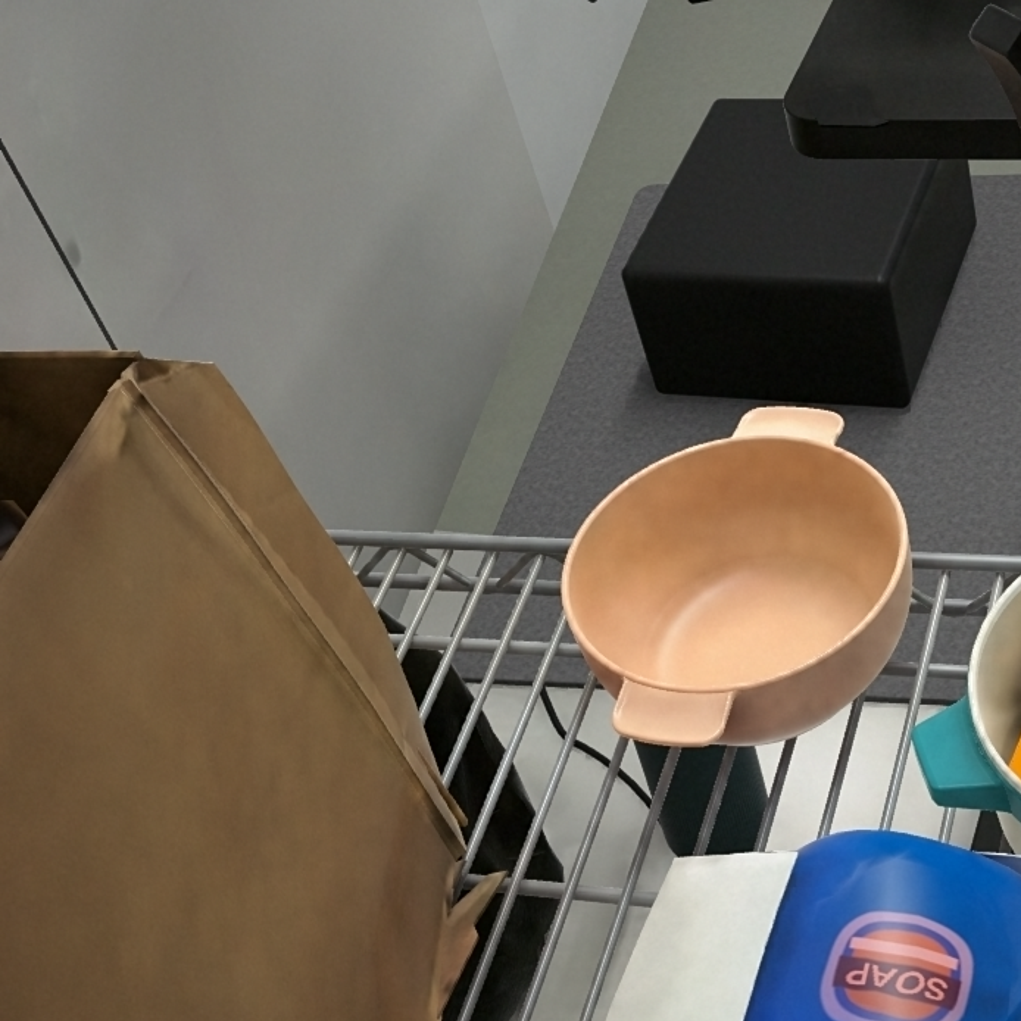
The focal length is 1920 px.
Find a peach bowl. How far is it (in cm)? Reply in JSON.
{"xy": [780, 584], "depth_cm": 70.1}
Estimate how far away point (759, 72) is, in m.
2.361
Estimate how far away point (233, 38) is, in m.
1.531
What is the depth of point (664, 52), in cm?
244.0
